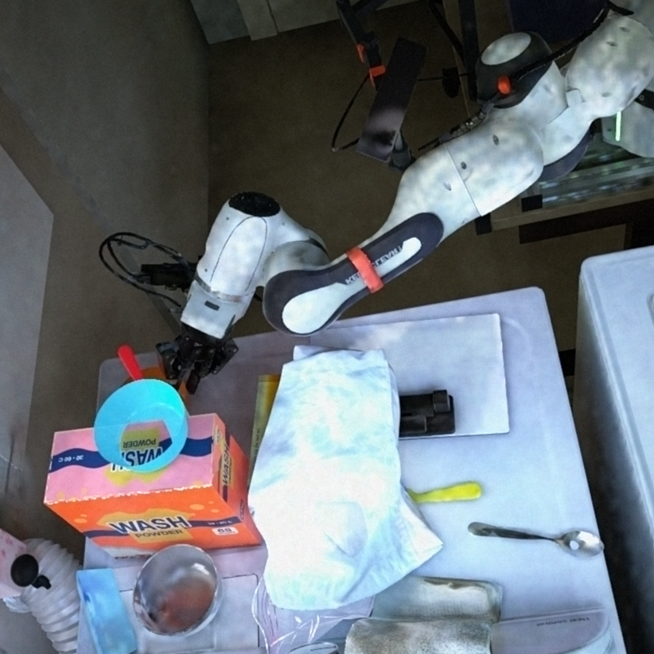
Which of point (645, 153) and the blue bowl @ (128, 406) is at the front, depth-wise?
blue bowl @ (128, 406)
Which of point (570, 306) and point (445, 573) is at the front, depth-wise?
point (445, 573)
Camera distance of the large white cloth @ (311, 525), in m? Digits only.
1.16
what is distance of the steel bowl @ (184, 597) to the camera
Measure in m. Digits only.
1.25
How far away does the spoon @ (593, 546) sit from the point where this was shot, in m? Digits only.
1.16
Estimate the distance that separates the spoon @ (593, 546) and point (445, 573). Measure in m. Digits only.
0.20
